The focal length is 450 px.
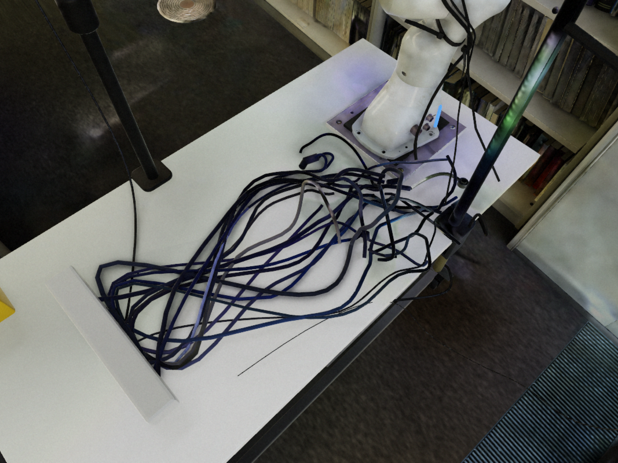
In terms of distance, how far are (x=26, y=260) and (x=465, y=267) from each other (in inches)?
57.80

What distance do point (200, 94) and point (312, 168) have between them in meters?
1.368

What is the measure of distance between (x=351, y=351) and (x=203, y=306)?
79.0 centimetres

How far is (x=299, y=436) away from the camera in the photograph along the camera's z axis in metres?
1.445

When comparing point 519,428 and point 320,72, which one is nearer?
point 320,72

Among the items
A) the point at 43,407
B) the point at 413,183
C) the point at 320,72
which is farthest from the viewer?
the point at 320,72

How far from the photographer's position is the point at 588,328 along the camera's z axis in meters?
1.651

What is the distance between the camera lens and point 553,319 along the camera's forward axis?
5.465 feet

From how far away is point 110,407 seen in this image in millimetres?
759

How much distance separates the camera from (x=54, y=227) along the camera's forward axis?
0.938 meters

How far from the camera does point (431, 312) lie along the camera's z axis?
1.664 meters

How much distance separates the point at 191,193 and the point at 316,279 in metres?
0.343

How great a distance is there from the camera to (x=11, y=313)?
836mm

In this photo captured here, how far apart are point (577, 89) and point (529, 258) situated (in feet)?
2.132

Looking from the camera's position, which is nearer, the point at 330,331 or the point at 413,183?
the point at 330,331

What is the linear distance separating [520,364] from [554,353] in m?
0.144

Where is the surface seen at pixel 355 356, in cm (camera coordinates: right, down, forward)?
(15.7, 41.9, 149.3)

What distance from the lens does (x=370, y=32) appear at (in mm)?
1917

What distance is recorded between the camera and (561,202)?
4.855ft

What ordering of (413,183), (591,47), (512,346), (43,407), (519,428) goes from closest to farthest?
1. (591,47)
2. (43,407)
3. (413,183)
4. (519,428)
5. (512,346)

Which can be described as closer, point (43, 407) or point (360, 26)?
point (43, 407)

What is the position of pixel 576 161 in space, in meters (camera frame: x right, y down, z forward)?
(0.900, -0.235, 1.463)

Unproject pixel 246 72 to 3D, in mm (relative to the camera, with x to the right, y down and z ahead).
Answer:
(-314, -806, 2266)
